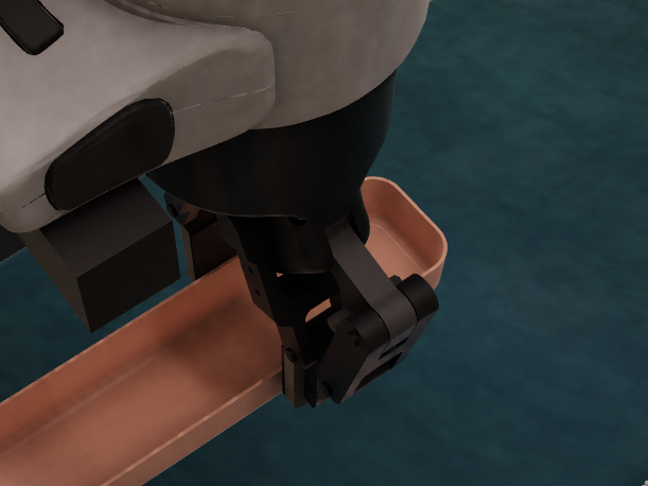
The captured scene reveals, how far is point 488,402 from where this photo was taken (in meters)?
0.622

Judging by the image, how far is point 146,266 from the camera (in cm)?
32.2

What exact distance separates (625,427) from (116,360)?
238 millimetres

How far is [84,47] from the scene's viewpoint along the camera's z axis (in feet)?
0.981

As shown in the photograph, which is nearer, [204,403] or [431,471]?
[204,403]

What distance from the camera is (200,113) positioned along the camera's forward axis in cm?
30.9

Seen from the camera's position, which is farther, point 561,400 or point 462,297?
point 462,297

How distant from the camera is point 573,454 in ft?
1.972

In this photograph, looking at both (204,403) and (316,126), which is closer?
(316,126)

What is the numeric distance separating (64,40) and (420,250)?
0.239 meters

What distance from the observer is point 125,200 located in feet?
1.041

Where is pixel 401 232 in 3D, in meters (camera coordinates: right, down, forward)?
(0.028, -0.004, 0.523)

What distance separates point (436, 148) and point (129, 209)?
46.1 cm

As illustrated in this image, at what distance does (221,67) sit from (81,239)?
5.0cm

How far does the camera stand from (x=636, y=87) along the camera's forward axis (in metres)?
0.813

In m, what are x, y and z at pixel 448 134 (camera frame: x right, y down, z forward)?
(0.066, -0.058, 0.773)

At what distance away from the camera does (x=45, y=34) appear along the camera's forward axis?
30.1cm
